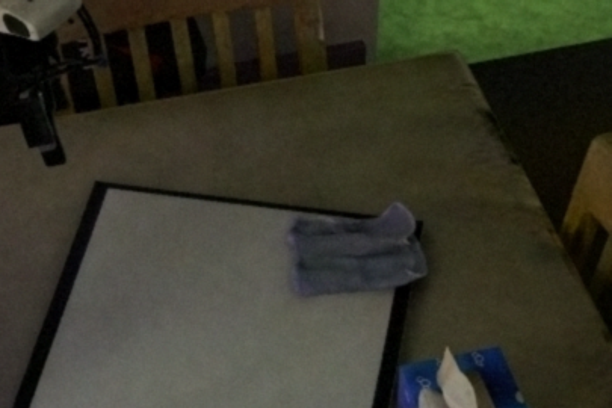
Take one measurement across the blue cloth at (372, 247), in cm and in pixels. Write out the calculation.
Real size ≈ 16.0 cm
Opposite edges: (294, 258), (419, 241)
Size in pixels = √((419 − 294)² + (258 − 241)²) = 126 px
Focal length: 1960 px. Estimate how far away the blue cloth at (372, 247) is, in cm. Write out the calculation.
Distance from the camera = focal length × real size / size in pixels = 1960 × 16.0 / 126 = 248.9 cm
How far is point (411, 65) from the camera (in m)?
2.74
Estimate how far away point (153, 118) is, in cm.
267.4
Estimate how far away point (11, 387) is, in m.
2.33
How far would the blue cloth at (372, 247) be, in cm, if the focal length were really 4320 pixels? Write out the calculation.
Distance from the camera = focal length × real size / size in pixels = 4320 × 16.0 / 126 = 548.6 cm
